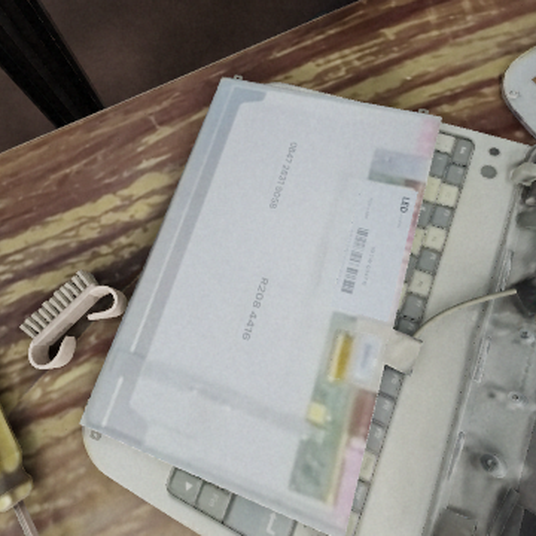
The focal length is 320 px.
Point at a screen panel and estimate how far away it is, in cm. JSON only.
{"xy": [244, 297], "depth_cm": 18.2}
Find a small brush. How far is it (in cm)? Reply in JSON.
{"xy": [82, 288], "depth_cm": 19.6}
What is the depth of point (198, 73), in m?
0.248
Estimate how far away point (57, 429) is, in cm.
19.4
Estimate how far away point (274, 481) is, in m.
0.158
